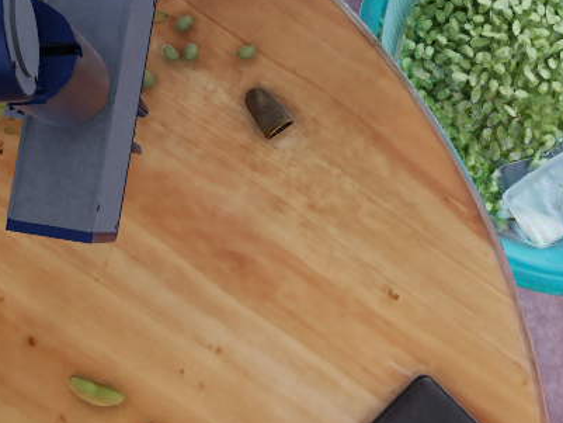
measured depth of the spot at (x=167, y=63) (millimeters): 694
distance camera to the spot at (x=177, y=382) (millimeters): 690
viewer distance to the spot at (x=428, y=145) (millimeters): 697
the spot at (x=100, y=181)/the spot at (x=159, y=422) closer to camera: spot at (x=100, y=181)
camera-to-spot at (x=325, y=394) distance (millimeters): 692
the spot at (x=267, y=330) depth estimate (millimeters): 692
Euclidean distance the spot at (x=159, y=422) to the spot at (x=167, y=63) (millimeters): 265
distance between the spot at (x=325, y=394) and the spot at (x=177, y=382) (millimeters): 110
